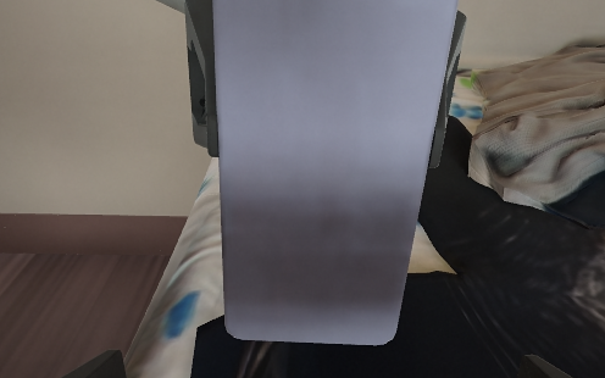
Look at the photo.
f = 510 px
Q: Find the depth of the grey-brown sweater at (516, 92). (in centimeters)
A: About 71.0 centimeters from the camera.
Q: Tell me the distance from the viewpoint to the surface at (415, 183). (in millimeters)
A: Depth: 177 millimeters.
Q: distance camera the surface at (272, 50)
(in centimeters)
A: 15.7 centimeters.
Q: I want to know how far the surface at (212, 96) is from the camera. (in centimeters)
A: About 17.5 centimeters from the camera.
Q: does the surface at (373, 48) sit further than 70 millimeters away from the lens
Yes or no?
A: yes
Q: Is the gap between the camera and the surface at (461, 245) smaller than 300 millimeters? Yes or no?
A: no
